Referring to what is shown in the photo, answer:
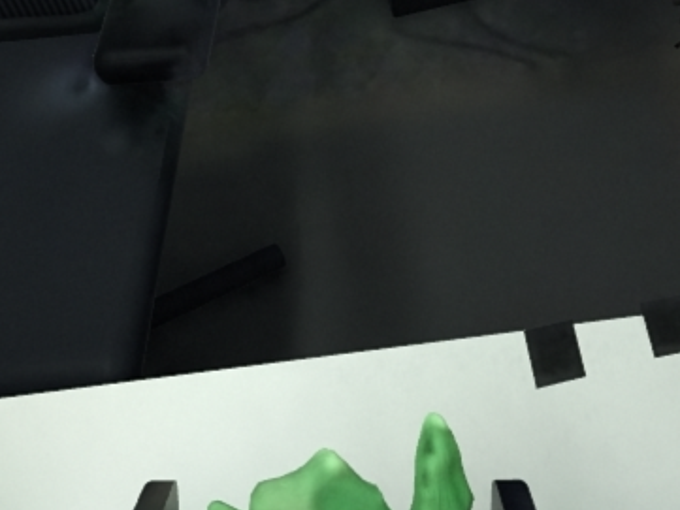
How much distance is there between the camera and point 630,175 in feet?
4.370

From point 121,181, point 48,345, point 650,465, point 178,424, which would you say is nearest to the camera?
point 650,465

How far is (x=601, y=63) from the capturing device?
1.480 meters

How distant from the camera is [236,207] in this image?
1409 mm

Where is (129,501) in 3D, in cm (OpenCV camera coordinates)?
(-7.3, 8.6, 31.1)

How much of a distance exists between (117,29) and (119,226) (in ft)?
0.682

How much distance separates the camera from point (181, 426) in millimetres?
325

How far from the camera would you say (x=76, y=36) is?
3.284 feet

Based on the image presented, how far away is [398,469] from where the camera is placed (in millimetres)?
303

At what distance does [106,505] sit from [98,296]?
1.593 feet

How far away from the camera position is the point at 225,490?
0.308m

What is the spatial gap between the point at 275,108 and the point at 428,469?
1.401 m

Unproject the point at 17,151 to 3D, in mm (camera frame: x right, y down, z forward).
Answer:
(-326, -105, 902)

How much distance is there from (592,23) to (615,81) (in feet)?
0.494

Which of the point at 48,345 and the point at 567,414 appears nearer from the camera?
the point at 567,414

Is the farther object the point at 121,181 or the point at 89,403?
the point at 121,181

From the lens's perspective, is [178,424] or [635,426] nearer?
[635,426]

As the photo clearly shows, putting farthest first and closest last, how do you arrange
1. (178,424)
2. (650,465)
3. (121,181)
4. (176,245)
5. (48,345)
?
1. (176,245)
2. (121,181)
3. (48,345)
4. (178,424)
5. (650,465)

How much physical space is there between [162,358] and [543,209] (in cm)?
59.6

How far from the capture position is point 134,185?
85.0 cm

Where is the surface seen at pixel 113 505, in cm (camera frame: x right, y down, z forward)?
(-7.8, 8.7, 31.1)

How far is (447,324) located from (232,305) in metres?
0.314

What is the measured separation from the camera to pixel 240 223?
1.389 metres
